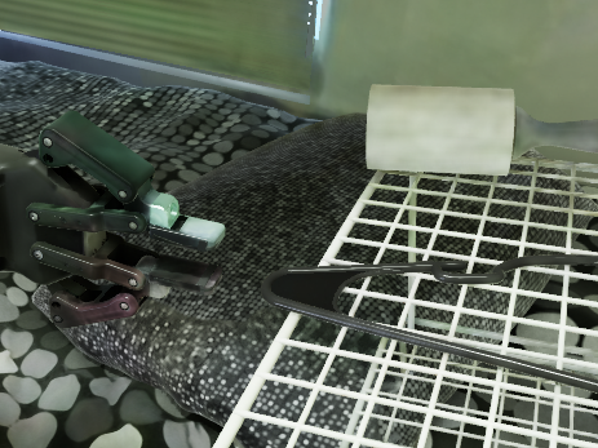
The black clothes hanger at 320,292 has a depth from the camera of 43.2 centimeters.
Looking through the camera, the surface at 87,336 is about 86.1 centimeters away.
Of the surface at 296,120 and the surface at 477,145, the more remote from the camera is the surface at 296,120.
